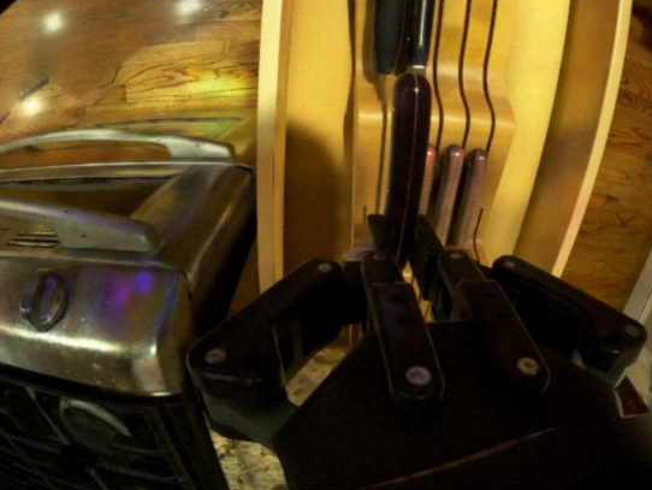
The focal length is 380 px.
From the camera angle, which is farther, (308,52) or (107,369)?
(308,52)

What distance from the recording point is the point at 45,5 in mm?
849

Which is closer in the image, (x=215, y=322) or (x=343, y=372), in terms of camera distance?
(x=343, y=372)

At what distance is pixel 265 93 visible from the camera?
254 mm

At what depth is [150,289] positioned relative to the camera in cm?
26.5

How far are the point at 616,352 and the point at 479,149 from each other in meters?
0.240

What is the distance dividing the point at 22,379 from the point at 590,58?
0.592 m

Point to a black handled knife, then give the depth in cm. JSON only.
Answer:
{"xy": [415, 58], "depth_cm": 25.2}

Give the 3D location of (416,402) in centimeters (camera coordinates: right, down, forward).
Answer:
(1.7, 3.0, 6.7)

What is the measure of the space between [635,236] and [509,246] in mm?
1468

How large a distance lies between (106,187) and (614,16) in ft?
1.982

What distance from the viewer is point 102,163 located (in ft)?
1.800

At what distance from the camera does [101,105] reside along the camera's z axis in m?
1.032

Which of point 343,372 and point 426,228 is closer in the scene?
point 343,372

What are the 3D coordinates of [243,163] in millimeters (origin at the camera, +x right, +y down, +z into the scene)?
(-127, -126, 565)

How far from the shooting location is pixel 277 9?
8.84 inches

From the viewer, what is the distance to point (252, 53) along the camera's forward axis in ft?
3.215

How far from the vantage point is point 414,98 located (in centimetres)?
12.2

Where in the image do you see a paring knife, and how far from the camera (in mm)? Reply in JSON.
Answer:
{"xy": [409, 116], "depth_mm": 125}
